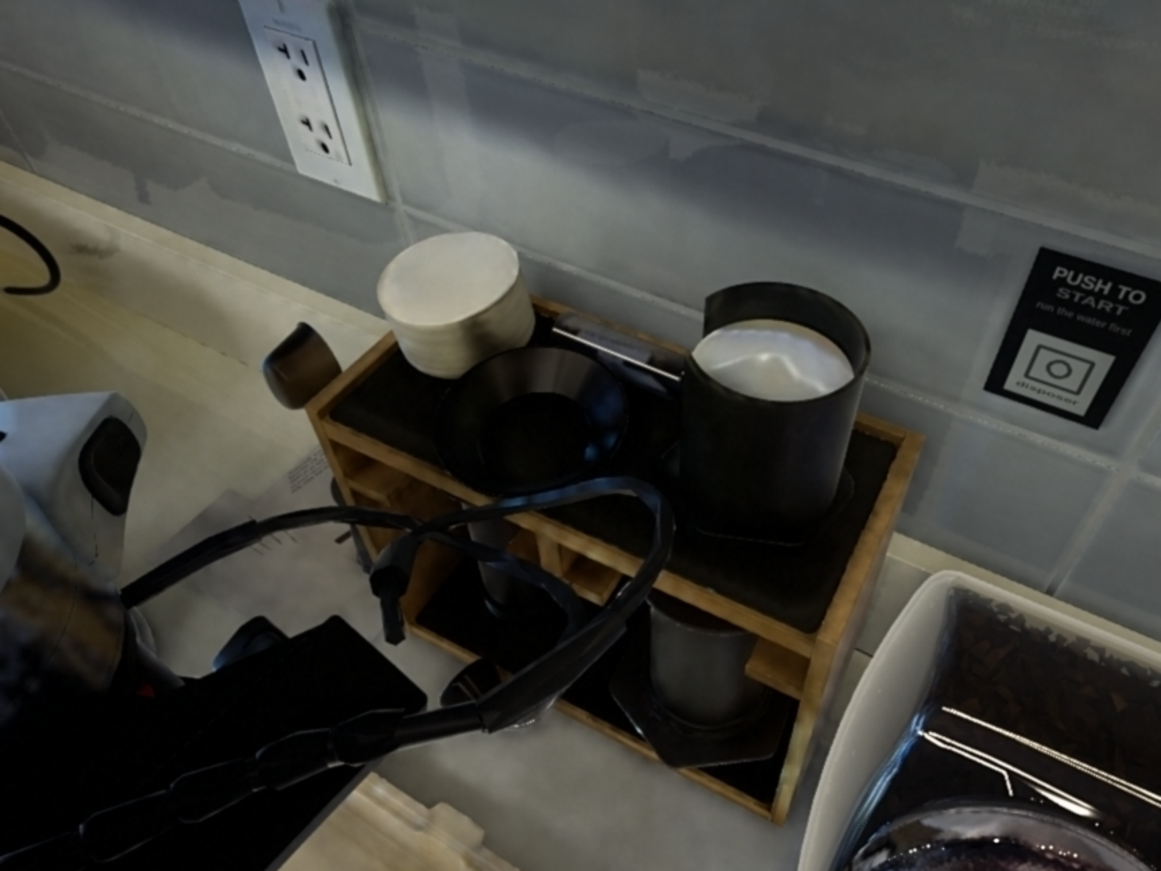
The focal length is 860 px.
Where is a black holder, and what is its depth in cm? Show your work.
Location: (728, 479)
Opposite edges: (682, 404), (851, 429)
Span in the image = sqrt((851 - 682)^2 + (429 - 404)^2) = 171 px
Real span: about 6.3 cm
Distance from the camera = focal length * real span / span in the image = 860 * 6.3 / 171 = 31.7 cm
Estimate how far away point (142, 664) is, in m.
0.248
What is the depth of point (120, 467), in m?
0.258
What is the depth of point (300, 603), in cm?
53.9
